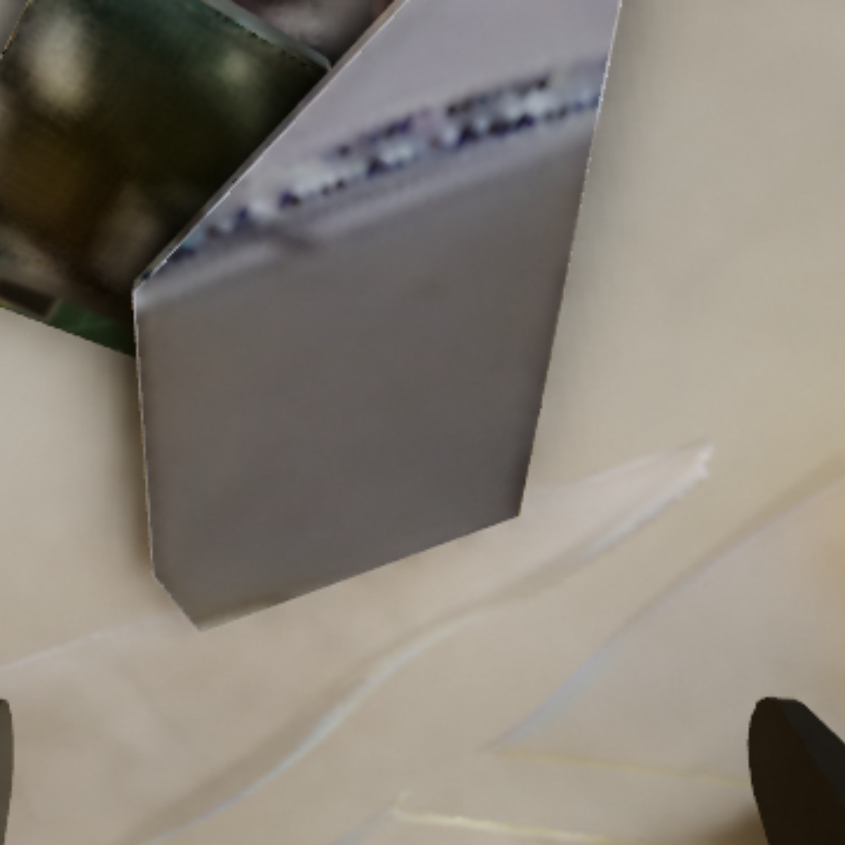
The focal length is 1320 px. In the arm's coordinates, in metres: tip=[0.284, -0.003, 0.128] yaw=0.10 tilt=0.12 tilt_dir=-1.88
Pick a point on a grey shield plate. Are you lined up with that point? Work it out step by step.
Grey shield plate: at (435, 146)
Spot straight below the gripper: (370, 389)
Error right in the picture ≈ 0.003 m
Error up in the picture ≈ 0.025 m
Picture right, in the arm's axes = (cos(yaw), sin(yaw)) = (cos(0.10), sin(0.10)) = (0.995, 0.100)
Picture up, in the arm's axes = (-sin(yaw), cos(yaw)) = (-0.100, 0.995)
Move = error right · picture right + error up · picture up = 0.003 · (0.995, 0.100) + 0.025 · (-0.100, 0.995) = (0.000, 0.025) m
Target = tip + move = (0.284, -0.003) + (0.000, 0.025) = (0.284, 0.022) m
Length of the move = √(0.000² + 0.025²) = 0.025 m
Lined up (within 0.02 m)? 0.025 ≥ 0.02, so no
